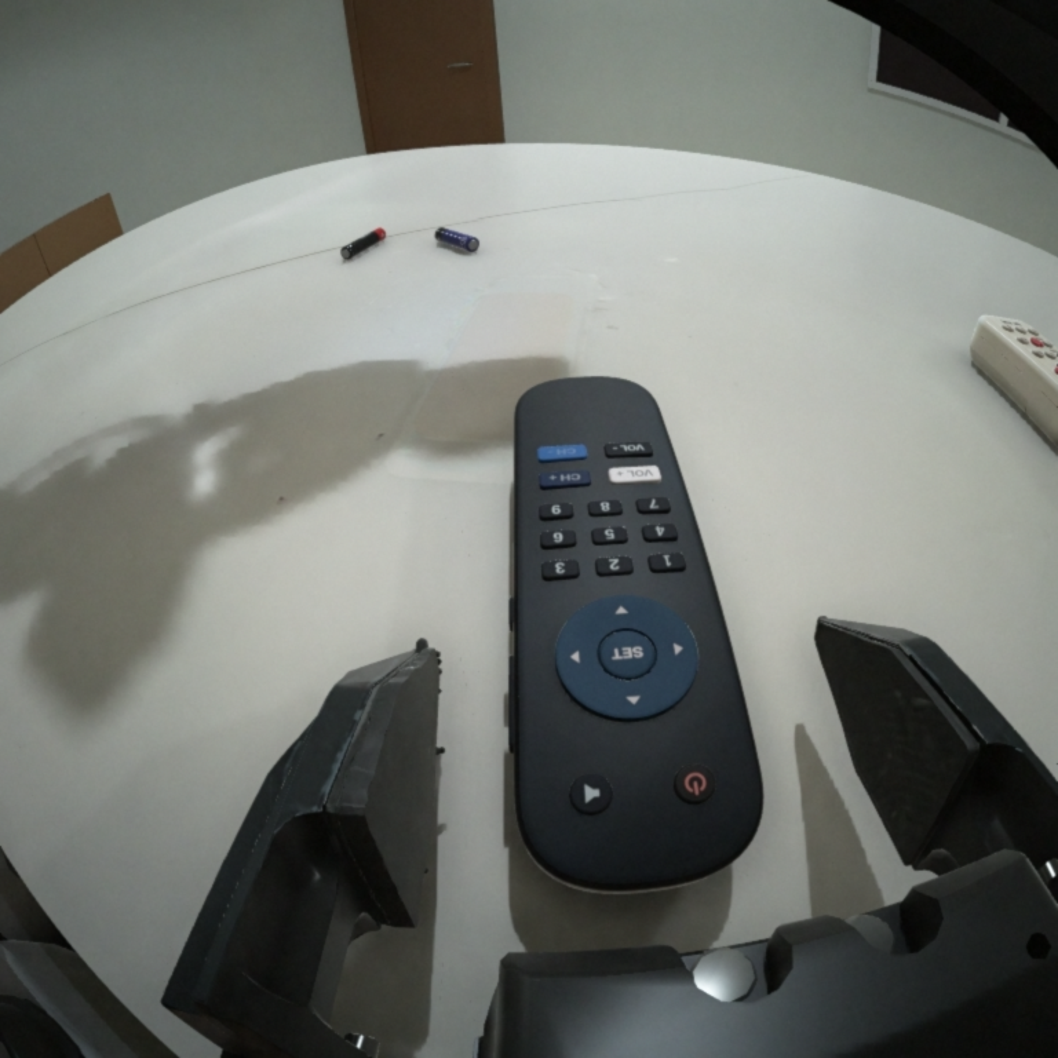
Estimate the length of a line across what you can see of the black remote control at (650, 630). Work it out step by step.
Real size ≈ 4.2 cm
Opposite edges: (512, 643), (725, 623)
Size in pixels = √((725 - 512)² + (643 - 623)²) = 214 px
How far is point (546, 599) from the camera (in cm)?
10.8
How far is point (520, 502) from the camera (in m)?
0.13
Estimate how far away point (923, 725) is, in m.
0.06
